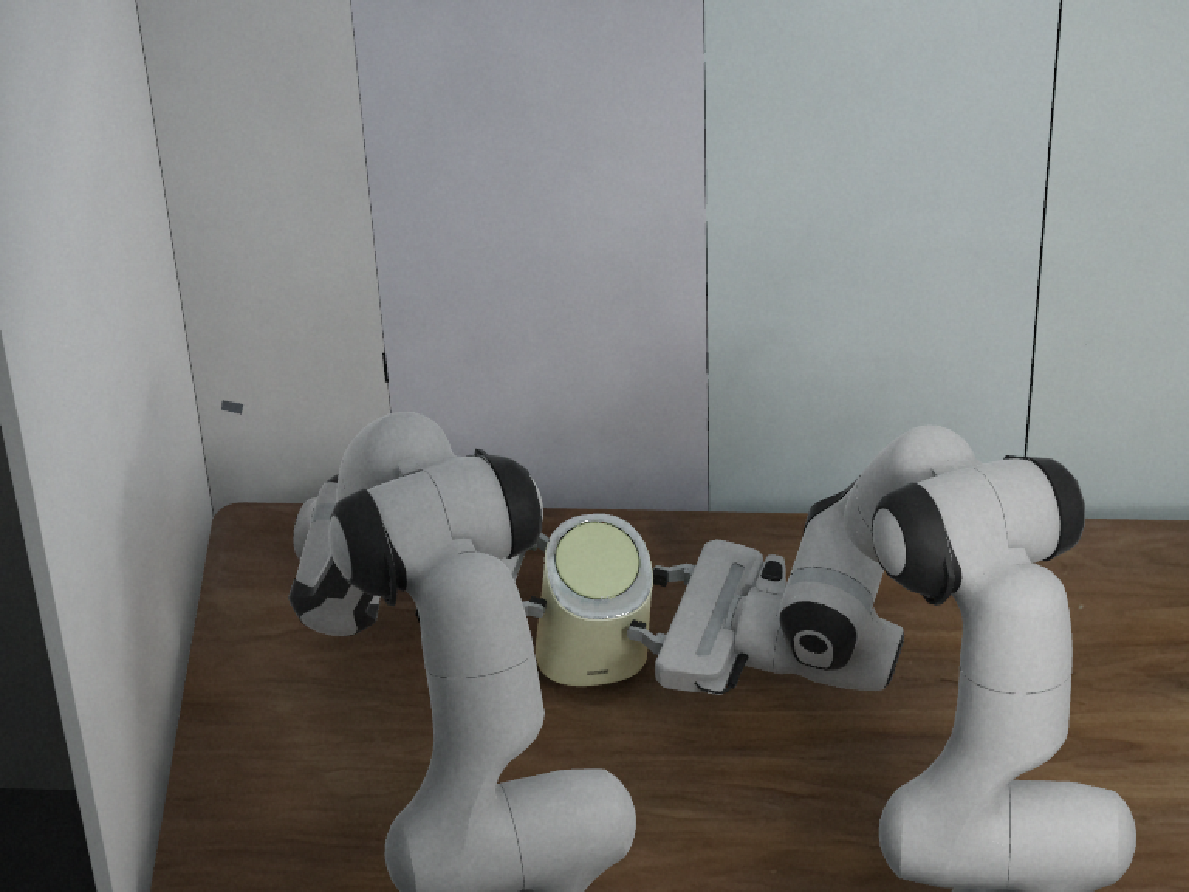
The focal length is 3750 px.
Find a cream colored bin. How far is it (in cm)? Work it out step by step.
Position in the image: (573, 652)
Endpoints: (588, 685), (602, 514)
Apparent size = sqrt((602 - 588)^2 + (685 - 514)^2) = 172 px
Physical size ≈ 20.1 cm
Distance from the camera = focal length * physical size / apparent size = 3750 * 20.1 / 172 = 438.2 cm
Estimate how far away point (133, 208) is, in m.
4.038
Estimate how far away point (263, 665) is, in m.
4.324
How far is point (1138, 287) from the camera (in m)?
4.260
